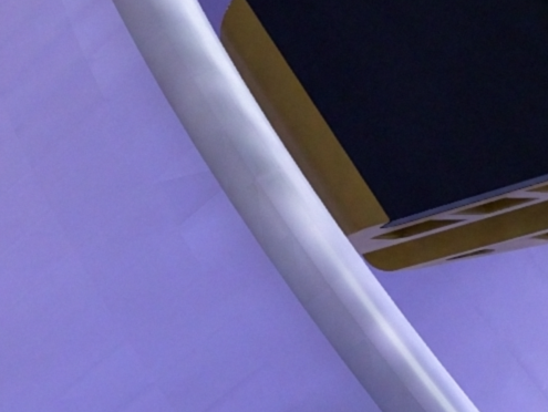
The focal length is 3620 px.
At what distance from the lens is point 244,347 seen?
396 mm

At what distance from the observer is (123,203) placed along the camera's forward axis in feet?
1.326

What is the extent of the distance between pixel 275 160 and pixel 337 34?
0.065 meters

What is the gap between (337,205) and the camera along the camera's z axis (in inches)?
17.66

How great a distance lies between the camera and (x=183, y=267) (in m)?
0.399

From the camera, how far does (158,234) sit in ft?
1.316

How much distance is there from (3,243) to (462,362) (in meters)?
0.175

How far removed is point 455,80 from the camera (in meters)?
0.439

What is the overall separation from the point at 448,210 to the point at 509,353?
12.9 cm

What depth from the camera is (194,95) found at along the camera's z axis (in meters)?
0.387

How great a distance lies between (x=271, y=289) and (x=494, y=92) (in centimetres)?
5.5

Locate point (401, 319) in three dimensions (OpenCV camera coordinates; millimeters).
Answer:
(13, 12, 382)

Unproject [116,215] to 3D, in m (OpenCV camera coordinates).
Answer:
(-0.018, 0.001, 0.404)

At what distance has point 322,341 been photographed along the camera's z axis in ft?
1.287

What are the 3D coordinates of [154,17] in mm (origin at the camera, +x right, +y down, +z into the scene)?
(-13, -20, 393)

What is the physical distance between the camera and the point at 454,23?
43.9 centimetres
